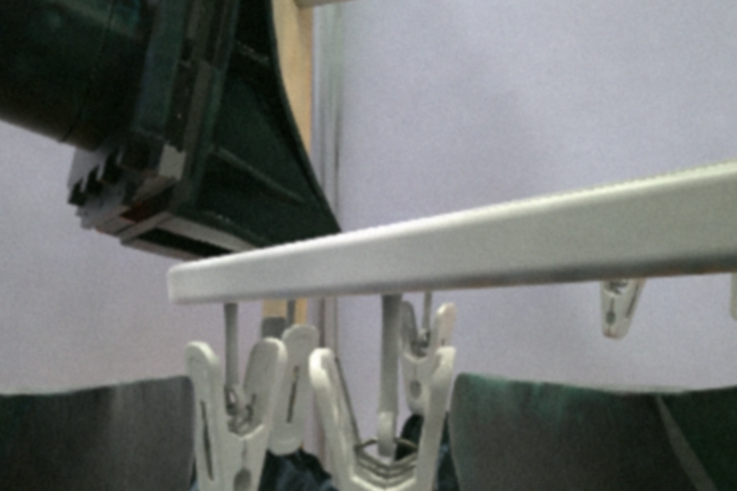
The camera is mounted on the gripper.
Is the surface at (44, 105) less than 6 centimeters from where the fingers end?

Nope.

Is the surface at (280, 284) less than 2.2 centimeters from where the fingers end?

Nope.

